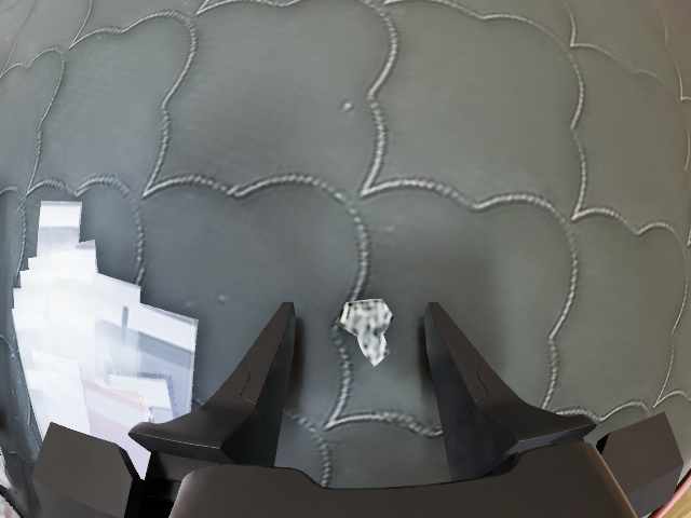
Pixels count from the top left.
Q1. What's the depth of point x=271, y=448 in this frame in millimeters?
A1. 105 mm

Q2. What's the depth of the small crumpled scrap located at x=365, y=315 in this frame in millimeters?
A2. 147 mm

Q3. What's the depth of point x=465, y=517 in this frame in millimeters?
A3. 19 mm

Q4. What's the depth of the plastic sleeve located at x=63, y=406 in this frame in millimeters?
A4. 150 mm

